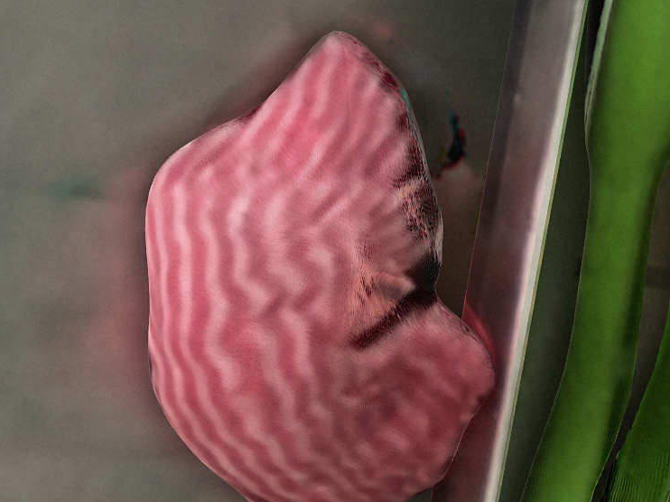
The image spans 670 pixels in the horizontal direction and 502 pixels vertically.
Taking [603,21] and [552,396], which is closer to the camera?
[603,21]

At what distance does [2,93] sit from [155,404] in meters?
0.082

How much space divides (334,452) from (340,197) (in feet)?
0.189

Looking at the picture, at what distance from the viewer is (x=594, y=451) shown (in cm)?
24.7

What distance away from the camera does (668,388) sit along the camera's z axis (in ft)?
0.888

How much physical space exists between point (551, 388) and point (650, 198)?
0.187ft

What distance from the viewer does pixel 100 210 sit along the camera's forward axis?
0.238 metres

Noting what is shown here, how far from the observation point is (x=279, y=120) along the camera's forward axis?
23.4 centimetres

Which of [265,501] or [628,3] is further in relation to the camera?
[265,501]

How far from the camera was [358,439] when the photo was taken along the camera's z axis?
23.5cm

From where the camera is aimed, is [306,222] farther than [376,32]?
No

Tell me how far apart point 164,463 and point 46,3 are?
0.367ft

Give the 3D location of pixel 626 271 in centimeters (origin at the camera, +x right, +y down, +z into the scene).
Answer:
(6.5, 0.5, 24.0)

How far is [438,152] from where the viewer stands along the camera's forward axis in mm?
279

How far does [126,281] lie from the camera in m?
0.243

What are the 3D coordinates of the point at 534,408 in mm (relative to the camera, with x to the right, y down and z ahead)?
(50, 39, 264)

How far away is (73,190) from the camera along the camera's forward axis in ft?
0.767
